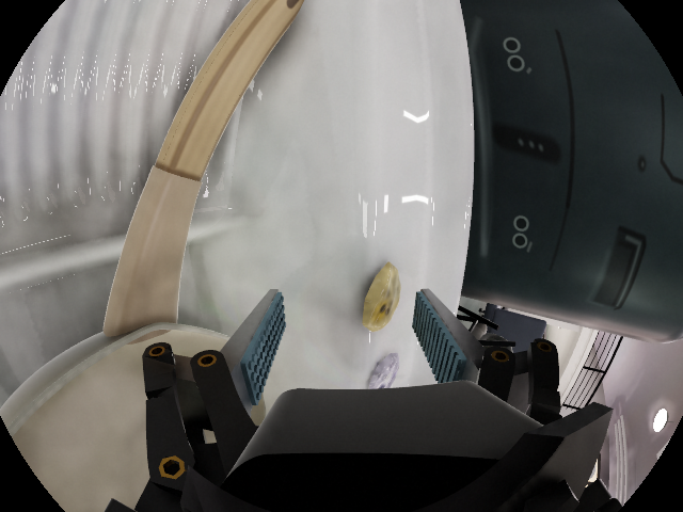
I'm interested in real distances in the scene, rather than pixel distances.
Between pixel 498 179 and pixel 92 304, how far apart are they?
0.451 meters

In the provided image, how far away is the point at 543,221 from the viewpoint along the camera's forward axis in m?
0.254

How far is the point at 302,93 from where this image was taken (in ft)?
0.406

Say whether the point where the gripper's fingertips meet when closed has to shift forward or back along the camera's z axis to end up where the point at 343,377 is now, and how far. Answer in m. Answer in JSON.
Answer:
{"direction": "forward", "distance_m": 0.022}

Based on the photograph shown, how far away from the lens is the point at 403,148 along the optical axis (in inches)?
5.31

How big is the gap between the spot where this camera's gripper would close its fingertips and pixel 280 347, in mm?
87

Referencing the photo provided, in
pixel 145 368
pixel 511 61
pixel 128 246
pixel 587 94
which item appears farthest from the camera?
pixel 511 61

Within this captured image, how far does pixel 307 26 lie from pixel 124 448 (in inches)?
14.02

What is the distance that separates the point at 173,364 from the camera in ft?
0.211

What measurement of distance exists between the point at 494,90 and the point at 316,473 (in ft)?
1.180

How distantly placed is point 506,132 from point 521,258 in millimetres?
168

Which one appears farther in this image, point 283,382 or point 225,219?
point 283,382

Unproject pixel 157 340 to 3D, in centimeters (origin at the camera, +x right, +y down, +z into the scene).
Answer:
(-13.9, 6.4, 15.4)

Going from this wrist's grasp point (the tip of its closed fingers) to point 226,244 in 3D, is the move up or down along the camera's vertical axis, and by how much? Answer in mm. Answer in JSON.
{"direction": "up", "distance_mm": 36}

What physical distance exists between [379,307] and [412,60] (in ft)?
0.501

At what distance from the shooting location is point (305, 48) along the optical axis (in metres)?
0.112

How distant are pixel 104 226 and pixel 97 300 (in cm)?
9.9

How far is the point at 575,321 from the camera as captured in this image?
0.298m

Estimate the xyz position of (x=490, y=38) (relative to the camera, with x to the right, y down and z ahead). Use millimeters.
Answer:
(180, -263, 198)

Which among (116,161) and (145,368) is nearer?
(145,368)

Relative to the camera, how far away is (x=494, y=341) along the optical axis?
3.055 ft

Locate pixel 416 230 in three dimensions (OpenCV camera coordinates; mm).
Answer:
(49, -16, 162)

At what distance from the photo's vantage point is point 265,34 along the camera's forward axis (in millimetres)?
94

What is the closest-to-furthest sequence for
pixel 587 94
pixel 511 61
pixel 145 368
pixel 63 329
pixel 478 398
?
pixel 478 398 → pixel 145 368 → pixel 63 329 → pixel 587 94 → pixel 511 61

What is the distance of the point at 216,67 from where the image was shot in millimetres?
86

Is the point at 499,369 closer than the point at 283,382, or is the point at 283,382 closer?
the point at 499,369

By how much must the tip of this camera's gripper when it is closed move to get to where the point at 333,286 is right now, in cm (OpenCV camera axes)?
(-0.9, -1.0, 0.6)
